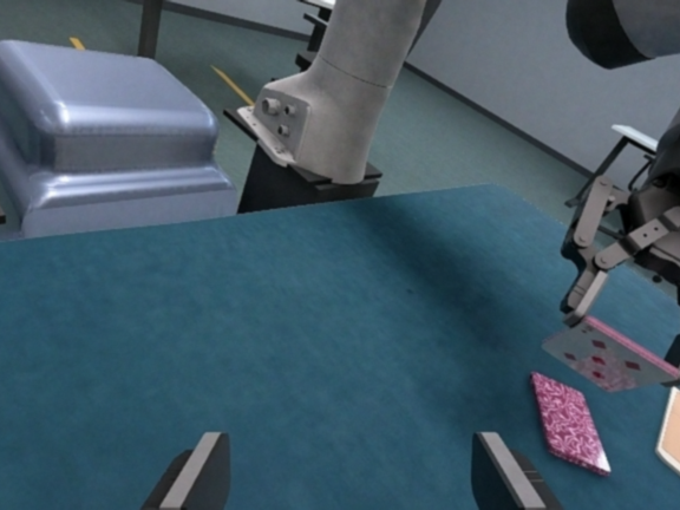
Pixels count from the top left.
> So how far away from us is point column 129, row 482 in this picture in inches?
9.2
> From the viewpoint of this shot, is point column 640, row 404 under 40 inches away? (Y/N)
Y
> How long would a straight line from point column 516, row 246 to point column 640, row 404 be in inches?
11.3
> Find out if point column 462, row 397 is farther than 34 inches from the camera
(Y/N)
N
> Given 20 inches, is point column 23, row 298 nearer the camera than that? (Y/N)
Y
